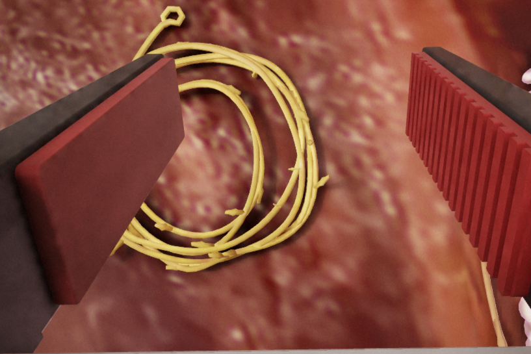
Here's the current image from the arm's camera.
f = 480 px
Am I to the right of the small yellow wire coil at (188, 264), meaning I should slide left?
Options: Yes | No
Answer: Yes
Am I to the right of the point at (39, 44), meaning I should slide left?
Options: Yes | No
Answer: Yes
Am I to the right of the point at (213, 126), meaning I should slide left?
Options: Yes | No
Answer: Yes
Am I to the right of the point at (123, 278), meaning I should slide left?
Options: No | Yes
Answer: Yes
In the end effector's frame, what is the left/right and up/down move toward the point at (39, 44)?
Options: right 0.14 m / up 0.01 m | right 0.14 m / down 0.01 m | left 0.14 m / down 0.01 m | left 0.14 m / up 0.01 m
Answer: left 0.14 m / down 0.01 m
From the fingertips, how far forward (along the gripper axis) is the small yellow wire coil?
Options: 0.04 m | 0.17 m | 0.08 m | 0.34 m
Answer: 0.08 m
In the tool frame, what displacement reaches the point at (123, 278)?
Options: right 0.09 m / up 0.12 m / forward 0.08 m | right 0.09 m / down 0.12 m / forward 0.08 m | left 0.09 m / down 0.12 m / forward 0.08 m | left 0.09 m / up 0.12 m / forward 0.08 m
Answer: left 0.09 m / down 0.12 m / forward 0.08 m
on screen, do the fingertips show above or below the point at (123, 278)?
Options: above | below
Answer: above
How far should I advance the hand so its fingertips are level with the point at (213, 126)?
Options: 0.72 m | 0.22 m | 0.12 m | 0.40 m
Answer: 0.12 m
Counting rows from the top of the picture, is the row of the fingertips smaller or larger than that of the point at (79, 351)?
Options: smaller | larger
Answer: smaller
